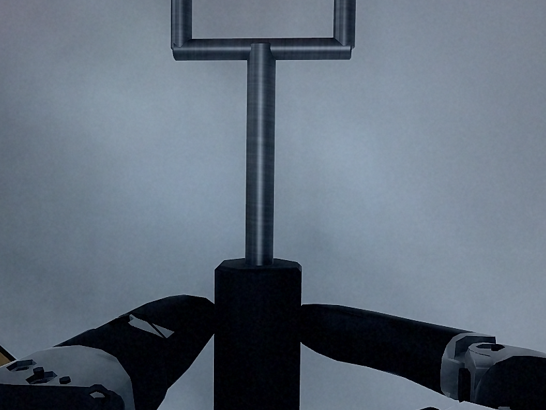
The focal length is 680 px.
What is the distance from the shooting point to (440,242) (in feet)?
0.79

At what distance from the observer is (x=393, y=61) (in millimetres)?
240

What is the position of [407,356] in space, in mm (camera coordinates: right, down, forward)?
(25, 28, 124)

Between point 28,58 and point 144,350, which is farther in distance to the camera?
point 28,58

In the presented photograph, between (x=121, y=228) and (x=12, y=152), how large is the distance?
51 millimetres

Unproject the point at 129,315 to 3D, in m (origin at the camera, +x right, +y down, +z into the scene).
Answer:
(-0.027, 0.021, 0.126)

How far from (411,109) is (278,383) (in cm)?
13.3

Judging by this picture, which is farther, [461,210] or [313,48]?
[461,210]

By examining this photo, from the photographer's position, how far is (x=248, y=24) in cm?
24.4

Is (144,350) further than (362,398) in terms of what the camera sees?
No

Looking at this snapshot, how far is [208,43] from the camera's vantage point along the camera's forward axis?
14.0 centimetres

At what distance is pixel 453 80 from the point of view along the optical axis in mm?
238

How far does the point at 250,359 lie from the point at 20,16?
17.7cm

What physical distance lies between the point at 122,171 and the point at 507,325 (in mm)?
148

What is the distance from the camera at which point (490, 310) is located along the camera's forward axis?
9.39 inches

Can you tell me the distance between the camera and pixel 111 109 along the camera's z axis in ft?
0.81

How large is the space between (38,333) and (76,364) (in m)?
0.16

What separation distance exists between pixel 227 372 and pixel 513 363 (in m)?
0.06

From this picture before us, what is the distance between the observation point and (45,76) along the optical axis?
0.819 feet

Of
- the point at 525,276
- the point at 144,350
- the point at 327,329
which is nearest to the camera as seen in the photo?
the point at 144,350

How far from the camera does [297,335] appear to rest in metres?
0.14

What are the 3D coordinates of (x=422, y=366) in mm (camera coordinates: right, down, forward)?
(27, 29, 121)

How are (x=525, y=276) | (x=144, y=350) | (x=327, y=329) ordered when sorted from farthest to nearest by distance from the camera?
(x=525, y=276) → (x=327, y=329) → (x=144, y=350)
